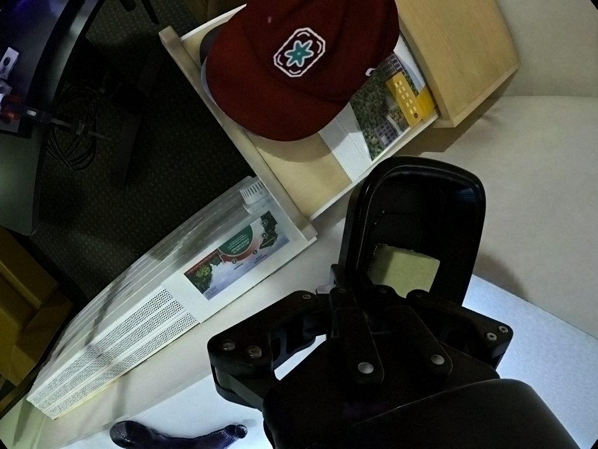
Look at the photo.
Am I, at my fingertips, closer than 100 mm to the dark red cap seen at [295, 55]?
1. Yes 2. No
2.
